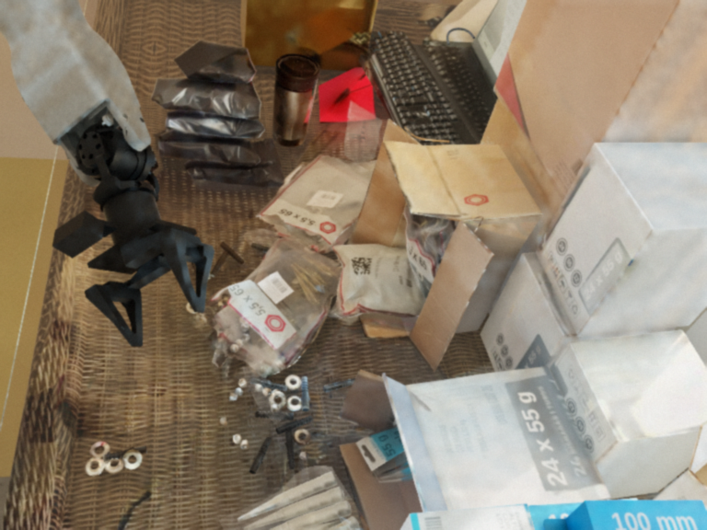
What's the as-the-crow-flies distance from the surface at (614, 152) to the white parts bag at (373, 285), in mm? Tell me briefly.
About 403 millimetres, straight-line.
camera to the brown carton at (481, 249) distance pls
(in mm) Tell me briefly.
About 842 millimetres from the camera.
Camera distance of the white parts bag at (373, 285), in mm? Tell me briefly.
Approximately 1034 millimetres.
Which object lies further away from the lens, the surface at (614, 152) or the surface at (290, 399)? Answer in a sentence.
That would be the surface at (290, 399).
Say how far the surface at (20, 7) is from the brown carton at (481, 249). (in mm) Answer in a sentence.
My estimate is 606 millimetres.
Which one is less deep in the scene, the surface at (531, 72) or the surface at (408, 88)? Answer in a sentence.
The surface at (531, 72) is in front.
